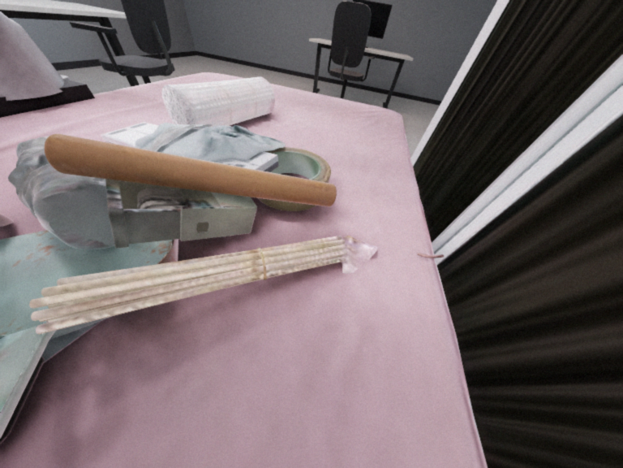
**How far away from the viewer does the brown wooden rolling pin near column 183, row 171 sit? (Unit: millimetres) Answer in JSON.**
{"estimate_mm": 146}

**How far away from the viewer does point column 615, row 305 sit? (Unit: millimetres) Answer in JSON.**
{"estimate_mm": 235}

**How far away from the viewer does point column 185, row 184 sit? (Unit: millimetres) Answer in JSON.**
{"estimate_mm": 152}

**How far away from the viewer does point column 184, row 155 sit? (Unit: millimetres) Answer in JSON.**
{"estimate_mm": 206}

